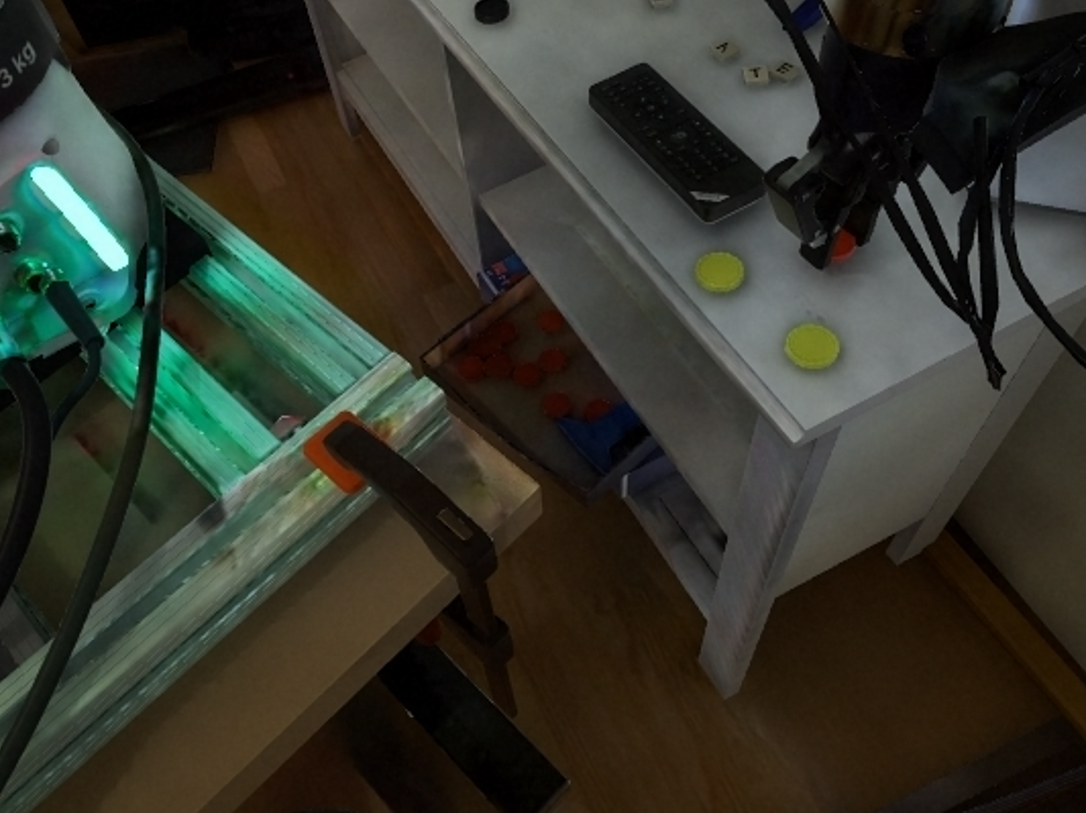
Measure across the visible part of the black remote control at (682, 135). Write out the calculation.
Real size ≈ 5.8 cm
Opposite edges: (649, 169), (702, 116)
Size in the image = sqrt((702 - 649)^2 + (169 - 116)^2) = 75 px
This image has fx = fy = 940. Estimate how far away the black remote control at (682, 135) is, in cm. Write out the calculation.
Distance from the camera = focal length * real size / size in the image = 940 * 5.8 / 75 = 72.7 cm
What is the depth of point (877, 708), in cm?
107.5
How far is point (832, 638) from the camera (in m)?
1.123
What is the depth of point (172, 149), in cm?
175.8
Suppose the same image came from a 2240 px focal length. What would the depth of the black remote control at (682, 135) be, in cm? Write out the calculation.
Distance from the camera = focal length * real size / size in the image = 2240 * 5.8 / 75 = 173.2 cm
